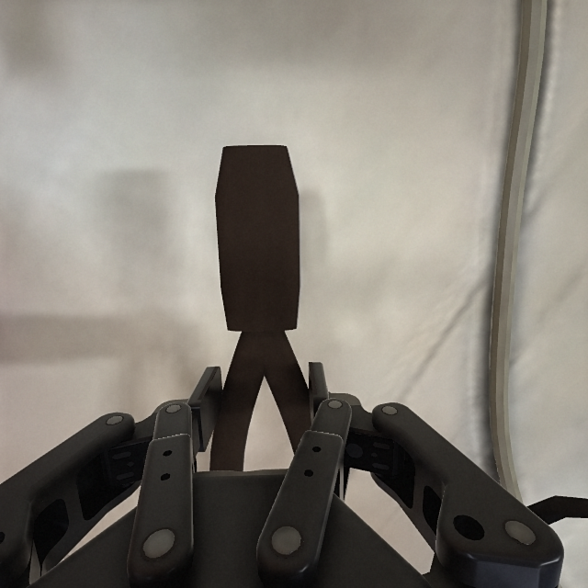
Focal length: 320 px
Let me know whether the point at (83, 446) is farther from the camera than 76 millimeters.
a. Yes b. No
a
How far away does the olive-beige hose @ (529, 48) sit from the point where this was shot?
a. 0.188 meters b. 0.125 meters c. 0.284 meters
a
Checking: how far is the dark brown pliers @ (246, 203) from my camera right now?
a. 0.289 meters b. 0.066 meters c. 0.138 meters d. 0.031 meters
c
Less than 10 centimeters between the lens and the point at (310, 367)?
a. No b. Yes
a
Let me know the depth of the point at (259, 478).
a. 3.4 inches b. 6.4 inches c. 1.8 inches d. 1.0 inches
a
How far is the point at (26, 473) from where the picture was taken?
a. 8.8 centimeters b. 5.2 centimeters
a
